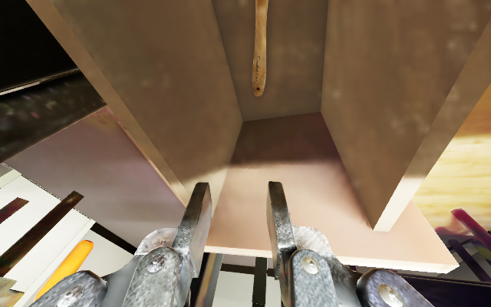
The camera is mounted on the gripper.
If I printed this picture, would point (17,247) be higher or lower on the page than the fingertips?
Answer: Lower.
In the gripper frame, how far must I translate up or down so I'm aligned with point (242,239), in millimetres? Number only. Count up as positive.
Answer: -90
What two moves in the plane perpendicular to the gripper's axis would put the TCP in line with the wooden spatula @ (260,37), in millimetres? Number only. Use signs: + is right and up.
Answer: [26, 97]
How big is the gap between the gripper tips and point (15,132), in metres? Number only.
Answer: 0.129
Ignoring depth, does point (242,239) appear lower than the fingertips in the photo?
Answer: Yes.
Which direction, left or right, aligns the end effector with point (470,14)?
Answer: right
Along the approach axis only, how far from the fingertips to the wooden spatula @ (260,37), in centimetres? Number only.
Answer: 22.0
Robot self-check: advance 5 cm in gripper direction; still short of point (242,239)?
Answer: No.
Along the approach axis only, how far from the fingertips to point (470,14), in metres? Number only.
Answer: 0.006
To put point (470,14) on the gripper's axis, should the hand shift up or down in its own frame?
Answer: up
